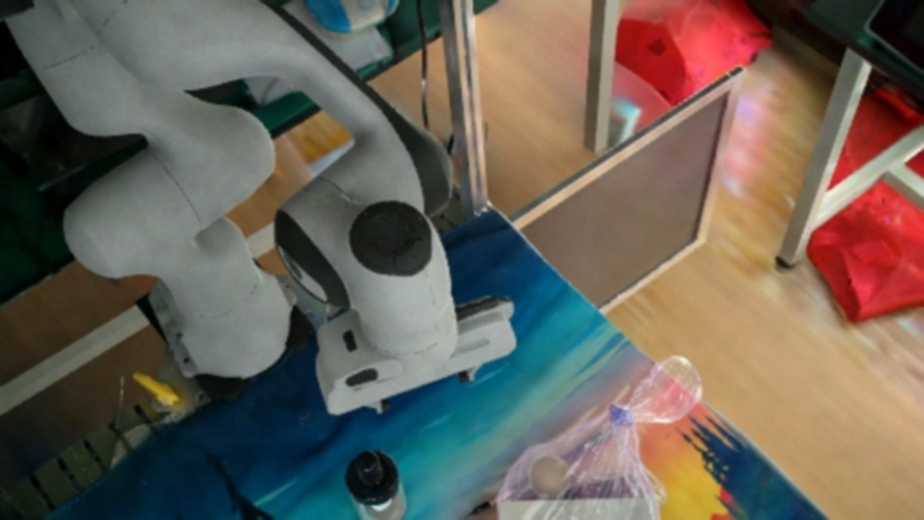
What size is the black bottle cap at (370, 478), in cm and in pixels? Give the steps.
Real size ≈ 6.7 cm
Opposite edges: (345, 478), (400, 478)
Apparent size = 400 - 345 = 55 px
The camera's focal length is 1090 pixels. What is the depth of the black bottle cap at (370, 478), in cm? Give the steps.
Distance = focal length · real size / apparent size = 1090 · 6.7 / 55 = 132.8 cm
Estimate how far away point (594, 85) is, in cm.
245.6
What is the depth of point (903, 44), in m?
1.759
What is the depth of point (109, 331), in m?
2.254
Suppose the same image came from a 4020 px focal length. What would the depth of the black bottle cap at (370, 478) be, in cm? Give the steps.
Distance = focal length · real size / apparent size = 4020 · 6.7 / 55 = 489.7 cm
